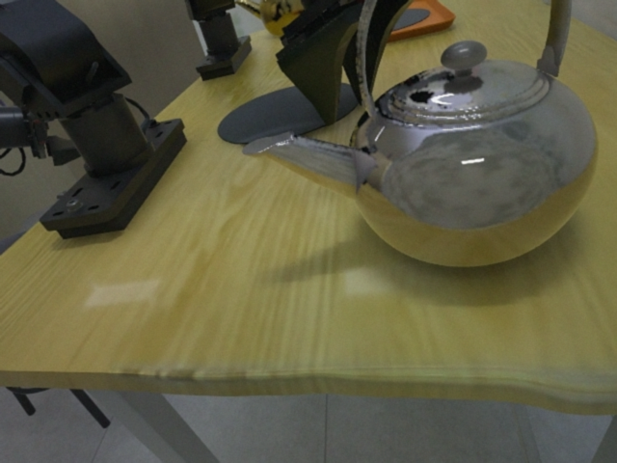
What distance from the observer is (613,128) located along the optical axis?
0.953ft

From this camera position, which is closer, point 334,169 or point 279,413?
point 334,169

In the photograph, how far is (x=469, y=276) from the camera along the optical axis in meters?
0.211

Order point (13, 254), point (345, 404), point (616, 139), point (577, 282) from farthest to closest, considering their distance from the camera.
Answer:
1. point (345, 404)
2. point (13, 254)
3. point (616, 139)
4. point (577, 282)

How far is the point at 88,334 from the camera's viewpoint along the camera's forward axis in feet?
0.802

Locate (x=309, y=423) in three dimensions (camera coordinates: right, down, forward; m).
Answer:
(0.003, 0.460, 0.924)

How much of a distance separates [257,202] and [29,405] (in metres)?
1.220

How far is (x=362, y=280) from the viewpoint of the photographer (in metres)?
0.227

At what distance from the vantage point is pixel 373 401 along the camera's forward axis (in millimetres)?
931

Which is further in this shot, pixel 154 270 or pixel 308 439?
pixel 308 439

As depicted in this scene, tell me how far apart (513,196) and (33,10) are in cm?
39.9

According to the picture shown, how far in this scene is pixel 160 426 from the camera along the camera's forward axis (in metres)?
0.426

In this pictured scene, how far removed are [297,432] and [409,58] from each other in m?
0.827

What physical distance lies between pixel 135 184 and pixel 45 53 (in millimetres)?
124

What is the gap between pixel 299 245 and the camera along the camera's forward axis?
0.266 metres

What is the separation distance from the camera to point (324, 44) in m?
0.331

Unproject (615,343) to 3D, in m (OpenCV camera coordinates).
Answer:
(0.131, 0.048, 0.164)
